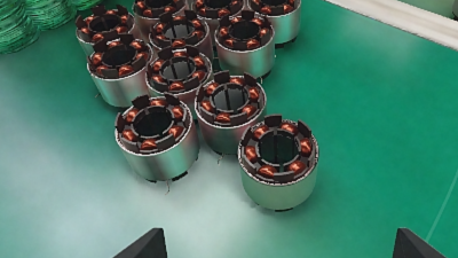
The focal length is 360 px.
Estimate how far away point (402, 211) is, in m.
0.211
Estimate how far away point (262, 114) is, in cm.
22.0
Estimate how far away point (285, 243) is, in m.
0.199
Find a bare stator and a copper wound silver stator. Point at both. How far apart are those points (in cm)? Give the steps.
Bare stator: at (164, 145), depth ≈ 19.9 cm
Copper wound silver stator: at (268, 133), depth ≈ 20.5 cm
Offset across the image ≈ 5.8 cm
Depth offset = 20.5 - 19.9 = 0.6 cm
Distance = √(offset across the image² + depth offset²) = √(5.8² + 0.6²) = 5.8 cm
